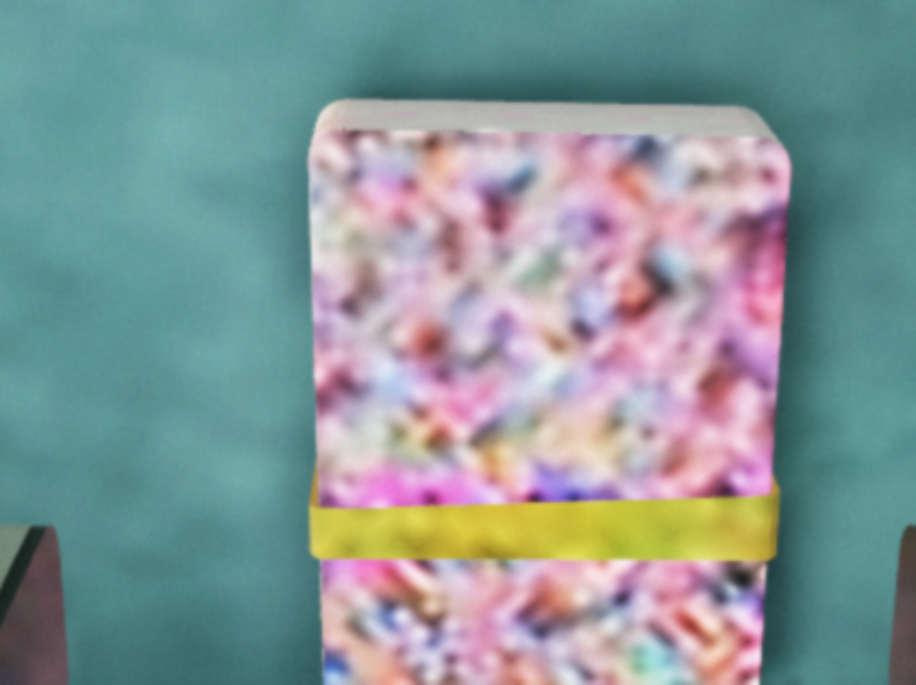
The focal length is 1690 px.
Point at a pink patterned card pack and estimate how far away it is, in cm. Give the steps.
Pixel: (590, 420)
Opposite edges: (315, 392), (776, 392)
Size in pixels = 776 - 315 = 461 px
True size ~ 5.6 cm
Distance = focal length * true size / size in pixels = 1690 * 5.6 / 461 = 20.5 cm
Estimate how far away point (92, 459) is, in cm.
22.5
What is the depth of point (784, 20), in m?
0.208
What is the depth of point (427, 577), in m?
0.214
